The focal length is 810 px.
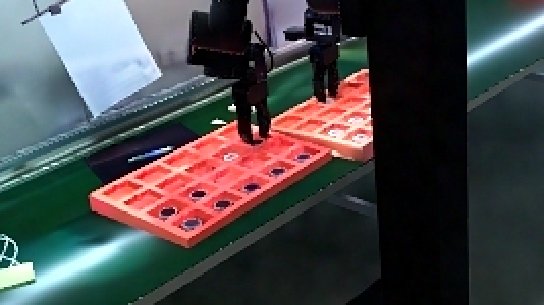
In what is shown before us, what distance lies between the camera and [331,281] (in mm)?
2933

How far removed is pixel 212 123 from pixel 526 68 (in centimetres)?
103.6

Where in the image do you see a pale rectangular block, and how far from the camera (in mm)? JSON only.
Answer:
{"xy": [3, 283], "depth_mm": 1730}

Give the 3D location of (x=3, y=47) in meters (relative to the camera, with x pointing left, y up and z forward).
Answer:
(0.662, 0.262, 2.102)

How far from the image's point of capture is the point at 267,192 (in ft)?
6.392

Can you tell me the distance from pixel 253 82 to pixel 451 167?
0.568 m

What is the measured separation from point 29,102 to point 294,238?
135.5 cm

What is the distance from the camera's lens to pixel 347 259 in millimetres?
3054

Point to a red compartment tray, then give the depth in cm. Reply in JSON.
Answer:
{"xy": [129, 204], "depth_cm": 195.7}

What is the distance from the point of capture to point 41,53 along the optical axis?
2.179 meters

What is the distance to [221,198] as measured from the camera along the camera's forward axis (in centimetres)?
194.9

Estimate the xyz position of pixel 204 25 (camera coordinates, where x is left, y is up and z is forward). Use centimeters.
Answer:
(13.7, 26.6, 171.9)

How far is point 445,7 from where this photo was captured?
166.5cm

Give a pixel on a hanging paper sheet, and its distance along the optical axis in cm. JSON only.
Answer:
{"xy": [82, 23], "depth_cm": 210.6}

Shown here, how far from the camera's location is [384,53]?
1756 mm

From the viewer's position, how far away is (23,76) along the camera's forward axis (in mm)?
2158

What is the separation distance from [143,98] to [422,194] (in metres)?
0.961
